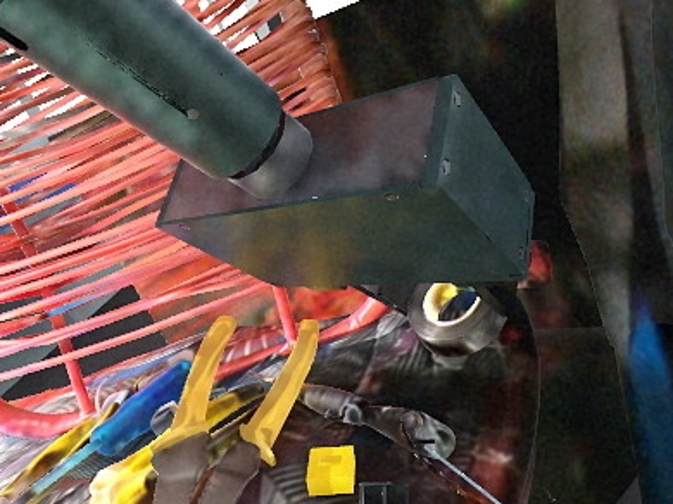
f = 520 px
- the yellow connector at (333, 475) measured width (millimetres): 23
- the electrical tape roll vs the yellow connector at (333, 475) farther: electrical tape roll
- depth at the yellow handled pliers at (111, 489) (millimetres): 272
